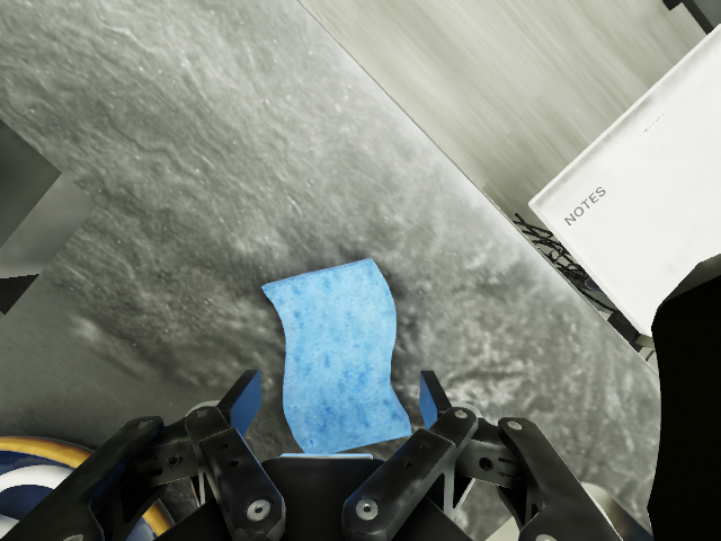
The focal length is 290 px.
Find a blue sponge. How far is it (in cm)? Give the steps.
Location: (335, 339)
Endpoints: (323, 269), (355, 447)
Span in pixels = sqrt((355 - 323)^2 + (447 - 269)^2) = 181 px
Actual span: about 11.4 cm
Depth = focal length * actual span / span in pixels = 290 * 11.4 / 181 = 18.3 cm
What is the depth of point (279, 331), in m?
0.199
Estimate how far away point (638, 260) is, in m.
0.311
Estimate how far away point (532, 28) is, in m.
0.974
